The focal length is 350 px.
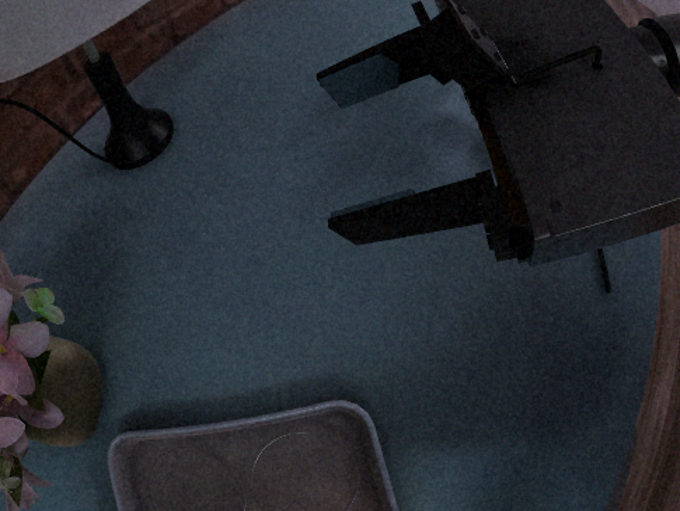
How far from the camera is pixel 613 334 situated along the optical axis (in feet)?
0.97

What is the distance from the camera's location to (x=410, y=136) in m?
0.38

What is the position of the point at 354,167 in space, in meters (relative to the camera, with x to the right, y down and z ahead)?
(0.015, -0.093, 0.363)

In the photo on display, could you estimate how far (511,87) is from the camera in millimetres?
118

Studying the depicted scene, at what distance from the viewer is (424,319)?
301 mm

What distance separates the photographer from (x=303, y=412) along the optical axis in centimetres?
23.8

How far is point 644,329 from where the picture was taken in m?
0.30

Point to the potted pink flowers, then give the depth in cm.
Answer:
(6, 375), 12.6 cm

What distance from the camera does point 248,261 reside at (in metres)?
0.32

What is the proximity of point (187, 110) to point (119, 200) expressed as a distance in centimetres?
14.8

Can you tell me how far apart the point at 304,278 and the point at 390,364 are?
0.349ft

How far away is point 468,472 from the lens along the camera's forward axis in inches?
9.70

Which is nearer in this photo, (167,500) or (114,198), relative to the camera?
(167,500)

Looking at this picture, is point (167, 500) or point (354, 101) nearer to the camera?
point (354, 101)

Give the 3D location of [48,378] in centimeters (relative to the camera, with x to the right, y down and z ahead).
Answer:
(-21.8, 9.9, 18.9)

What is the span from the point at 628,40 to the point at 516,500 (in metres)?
0.34

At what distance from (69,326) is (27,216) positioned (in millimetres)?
183

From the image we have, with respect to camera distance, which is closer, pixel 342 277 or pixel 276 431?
pixel 276 431
